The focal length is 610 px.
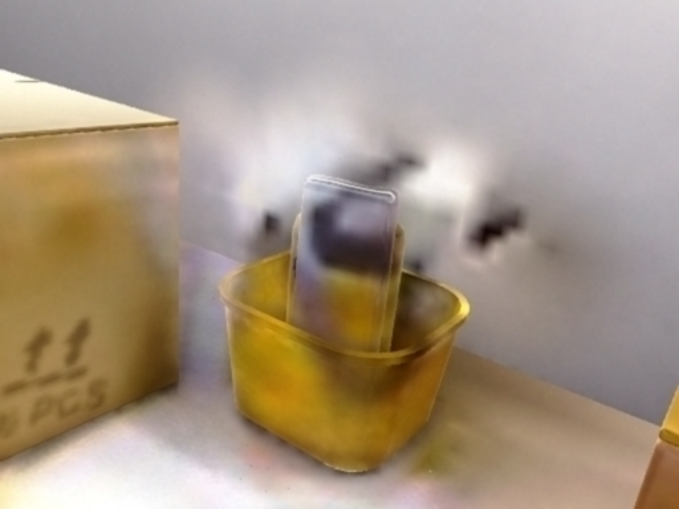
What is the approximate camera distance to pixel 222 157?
2.587ft

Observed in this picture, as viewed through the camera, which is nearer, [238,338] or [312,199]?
[312,199]

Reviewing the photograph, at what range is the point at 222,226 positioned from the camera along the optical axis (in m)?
0.821

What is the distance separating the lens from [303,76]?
68.5 centimetres

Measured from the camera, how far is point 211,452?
463 mm

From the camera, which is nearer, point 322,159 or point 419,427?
point 419,427

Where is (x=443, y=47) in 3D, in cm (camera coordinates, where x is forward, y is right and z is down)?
(58.4, 10.0, -19.9)

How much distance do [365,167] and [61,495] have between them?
16.69 inches

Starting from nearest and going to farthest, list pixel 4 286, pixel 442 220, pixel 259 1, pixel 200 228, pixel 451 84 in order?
pixel 4 286, pixel 451 84, pixel 442 220, pixel 259 1, pixel 200 228

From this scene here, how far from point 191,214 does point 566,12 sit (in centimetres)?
54.2

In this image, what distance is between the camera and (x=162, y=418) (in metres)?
0.495

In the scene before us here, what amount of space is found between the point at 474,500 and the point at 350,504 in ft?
0.300

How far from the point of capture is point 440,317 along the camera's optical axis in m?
0.521

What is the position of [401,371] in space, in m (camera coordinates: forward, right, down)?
(0.417, 0.042, 0.081)

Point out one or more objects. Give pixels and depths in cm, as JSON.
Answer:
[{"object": "grey pack", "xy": [353, 273], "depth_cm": 43.5}, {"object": "yellow container", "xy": [325, 391], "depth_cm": 42.6}]

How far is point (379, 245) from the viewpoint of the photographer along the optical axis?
0.419 metres

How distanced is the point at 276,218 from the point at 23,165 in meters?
0.400

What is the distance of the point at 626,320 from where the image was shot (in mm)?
551
